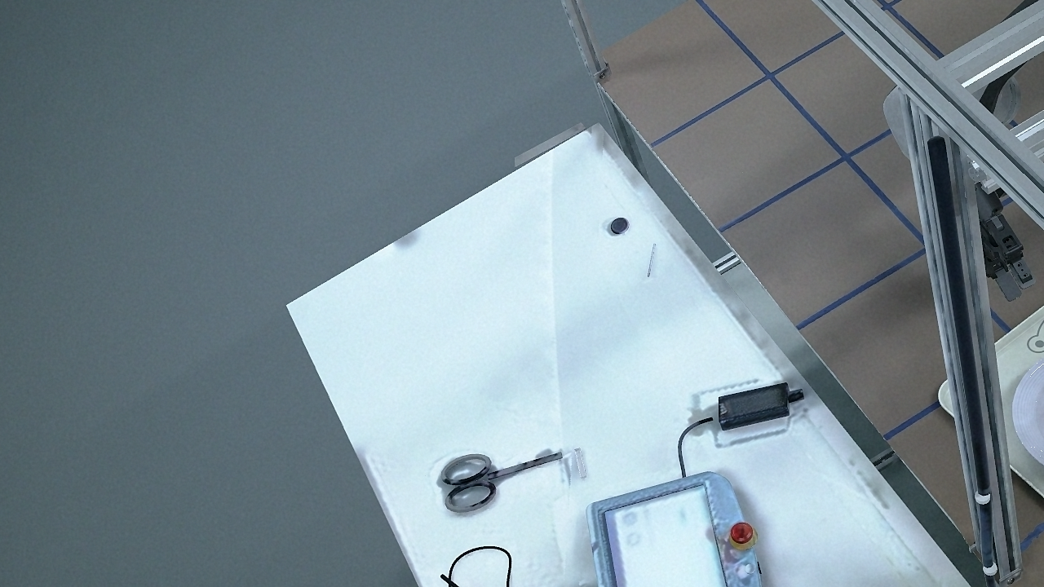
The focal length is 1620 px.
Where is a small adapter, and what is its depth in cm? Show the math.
Location: (755, 403)
Edges: (718, 414), (804, 395)
Apparent span = sqrt((804 - 718)^2 + (414 - 395)^2) = 88 px
Actual span ≈ 13.2 cm
Distance from the camera = focal length * actual span / apparent span = 1620 * 13.2 / 88 = 243.0 cm
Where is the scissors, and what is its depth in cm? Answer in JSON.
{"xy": [475, 478], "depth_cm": 256.2}
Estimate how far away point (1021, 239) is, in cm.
243.9
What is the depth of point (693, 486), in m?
2.40
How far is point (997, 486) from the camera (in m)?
1.94
